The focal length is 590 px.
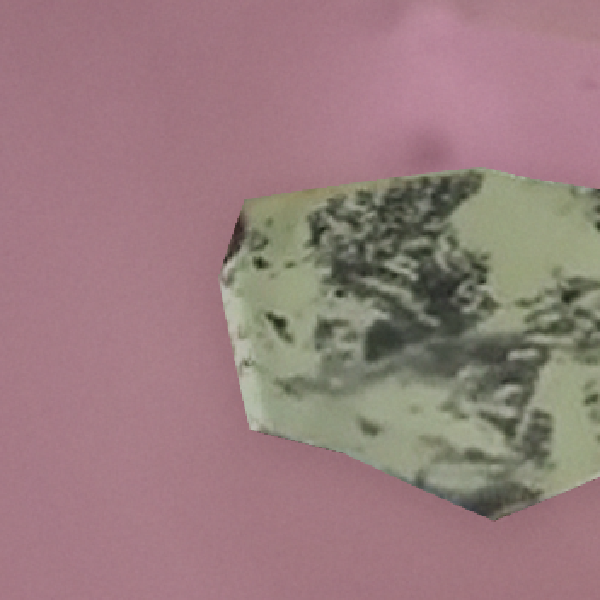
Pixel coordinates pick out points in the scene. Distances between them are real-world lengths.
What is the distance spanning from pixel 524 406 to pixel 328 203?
0.058 metres

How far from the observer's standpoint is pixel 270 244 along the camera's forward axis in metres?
0.124

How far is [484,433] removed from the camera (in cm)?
9.4

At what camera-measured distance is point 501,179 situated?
0.111 meters

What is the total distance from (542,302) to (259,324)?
54 millimetres

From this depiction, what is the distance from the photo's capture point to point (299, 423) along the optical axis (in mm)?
107

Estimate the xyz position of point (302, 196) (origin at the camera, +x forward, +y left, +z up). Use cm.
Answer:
(12.6, 0.0, 2.2)

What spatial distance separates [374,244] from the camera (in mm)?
115

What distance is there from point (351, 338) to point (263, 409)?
0.070ft

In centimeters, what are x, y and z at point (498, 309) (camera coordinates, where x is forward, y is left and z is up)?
(10.2, -3.5, -0.2)

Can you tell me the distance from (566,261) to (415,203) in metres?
0.032

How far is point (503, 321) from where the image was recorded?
0.329 feet

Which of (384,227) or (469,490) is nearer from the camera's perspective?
(469,490)

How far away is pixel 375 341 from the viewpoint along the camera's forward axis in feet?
0.353

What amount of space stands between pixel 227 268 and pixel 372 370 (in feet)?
0.130

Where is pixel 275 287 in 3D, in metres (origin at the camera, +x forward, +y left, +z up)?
(0.119, 0.005, 0.003)

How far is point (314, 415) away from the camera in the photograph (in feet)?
0.348

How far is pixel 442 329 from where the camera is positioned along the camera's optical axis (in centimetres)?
10.4

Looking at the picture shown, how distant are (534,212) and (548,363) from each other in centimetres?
3.1
